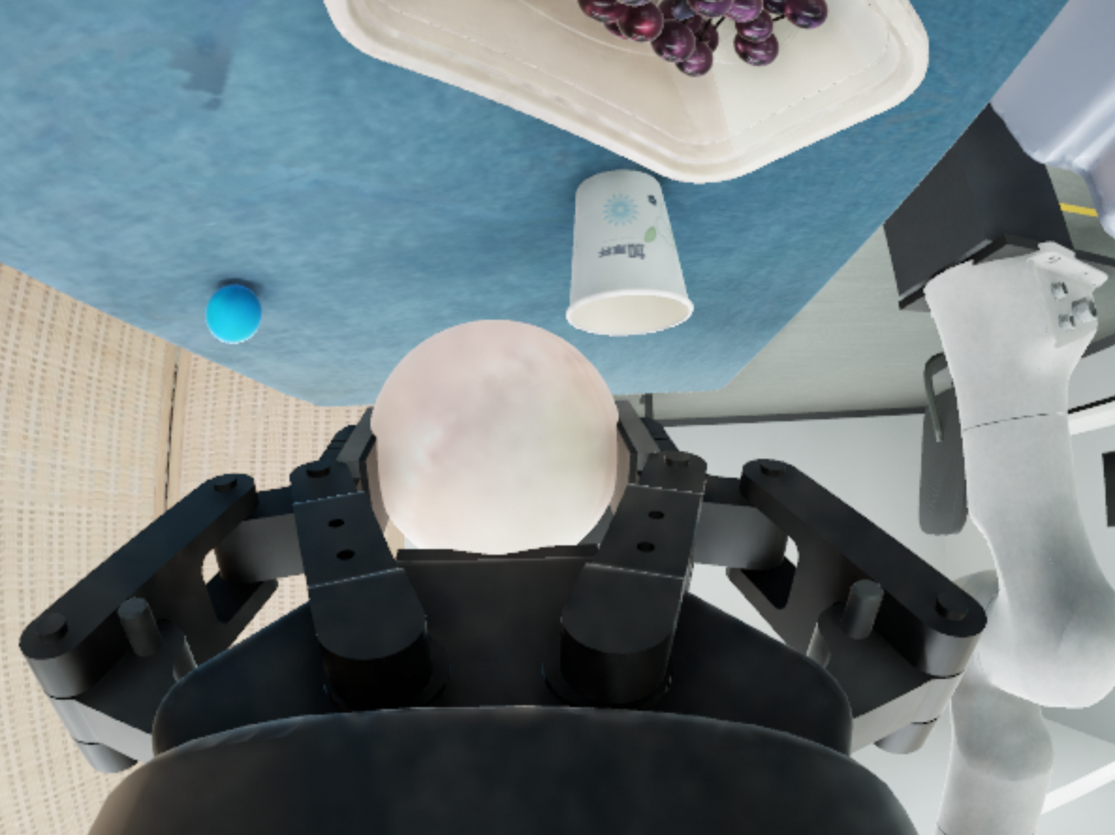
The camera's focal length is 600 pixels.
the white paper cup - width = 2.3 inches
the white paper cup z distance from camera = 12.3 inches
more distant: the light beige ball at (502, 448) or the blue ball at (239, 311) = The blue ball
Euclidean distance the light beige ball at (502, 448) to the blue ball at (239, 311) = 16.0 inches
